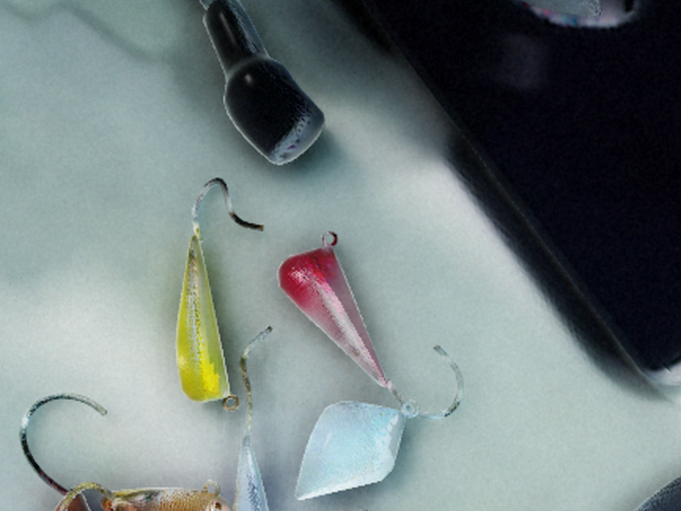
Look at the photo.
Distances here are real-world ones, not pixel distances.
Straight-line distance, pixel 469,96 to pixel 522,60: 1.7 cm.
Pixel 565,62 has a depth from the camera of 18.6 cm.
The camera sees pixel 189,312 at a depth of 15.7 cm.
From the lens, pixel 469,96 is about 18.3 cm away.
